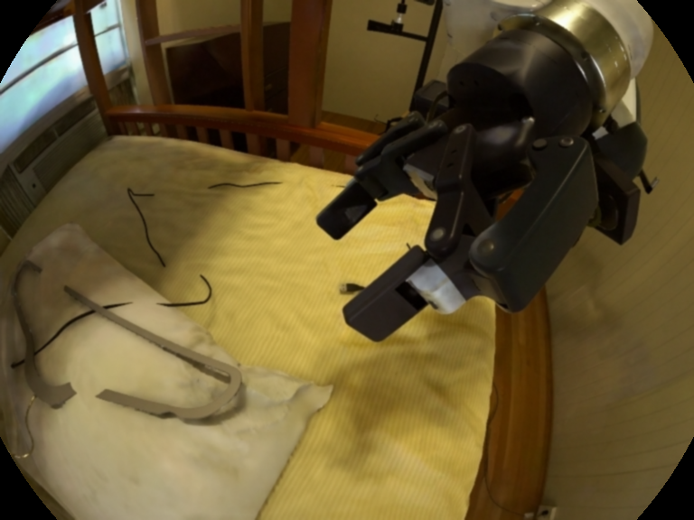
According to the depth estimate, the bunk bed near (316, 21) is 37.8 cm from the camera.
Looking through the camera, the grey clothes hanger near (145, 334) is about 21.8 cm away.
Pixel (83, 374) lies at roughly 15.8 cm from the camera.
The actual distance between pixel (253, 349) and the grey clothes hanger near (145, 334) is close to 19.1 cm.
